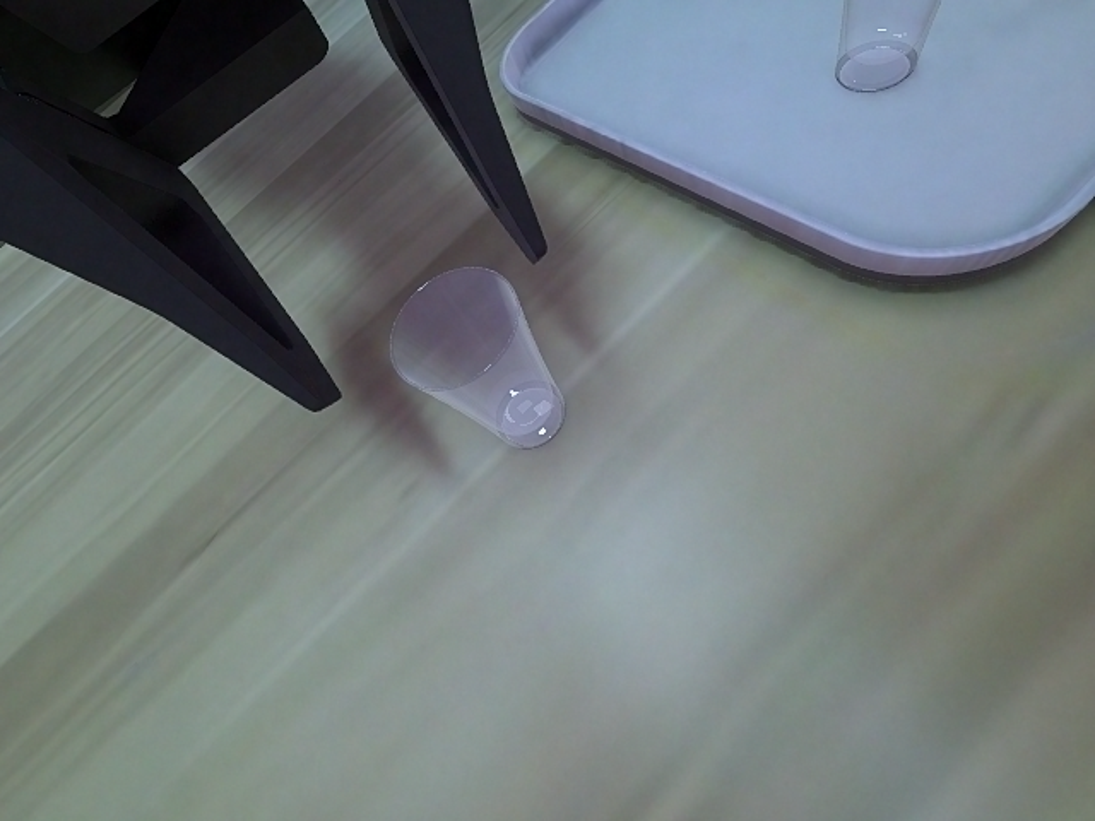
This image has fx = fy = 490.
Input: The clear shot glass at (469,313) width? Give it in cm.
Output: About 3.0 centimetres.
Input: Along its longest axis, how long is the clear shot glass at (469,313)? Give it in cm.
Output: About 4.9 centimetres.
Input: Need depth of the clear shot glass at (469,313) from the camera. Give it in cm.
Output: About 13.2 centimetres.
